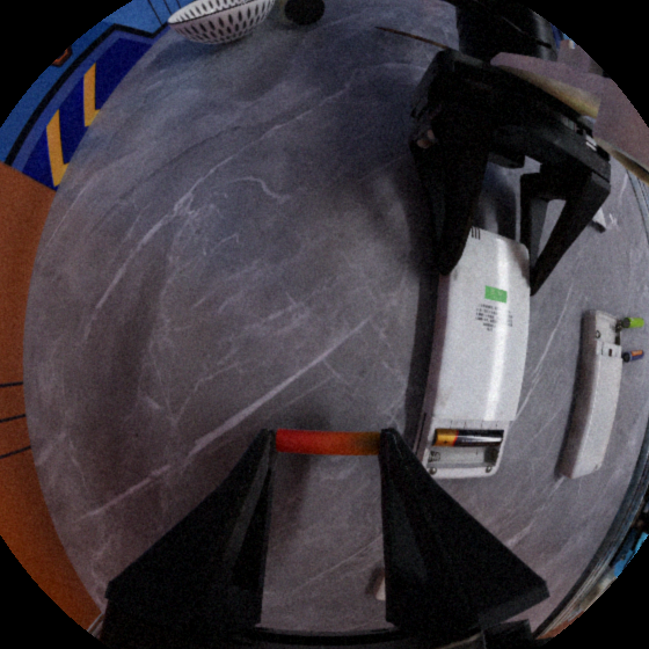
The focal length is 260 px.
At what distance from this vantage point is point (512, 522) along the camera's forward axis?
12.2 centimetres

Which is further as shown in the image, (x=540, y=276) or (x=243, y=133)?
(x=243, y=133)

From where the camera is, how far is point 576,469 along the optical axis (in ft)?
0.354

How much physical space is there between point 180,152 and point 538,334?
0.275 metres

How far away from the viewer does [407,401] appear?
129 mm

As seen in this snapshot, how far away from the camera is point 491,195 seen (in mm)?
137

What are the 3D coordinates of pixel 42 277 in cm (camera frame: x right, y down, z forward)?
(-26.4, -4.7, 14.2)

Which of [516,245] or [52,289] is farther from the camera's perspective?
[52,289]

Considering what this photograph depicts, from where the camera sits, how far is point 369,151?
0.457 feet

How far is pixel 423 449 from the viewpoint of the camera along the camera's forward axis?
0.117m

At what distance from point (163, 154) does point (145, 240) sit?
73mm

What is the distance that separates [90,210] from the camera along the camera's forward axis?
0.143 meters

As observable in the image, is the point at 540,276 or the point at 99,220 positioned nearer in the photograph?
the point at 540,276

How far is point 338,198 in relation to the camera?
5.39 inches

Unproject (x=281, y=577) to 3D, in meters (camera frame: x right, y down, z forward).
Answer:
(-0.031, 0.176, 0.122)

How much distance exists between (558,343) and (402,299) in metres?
0.122

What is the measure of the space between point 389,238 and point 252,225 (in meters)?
0.076
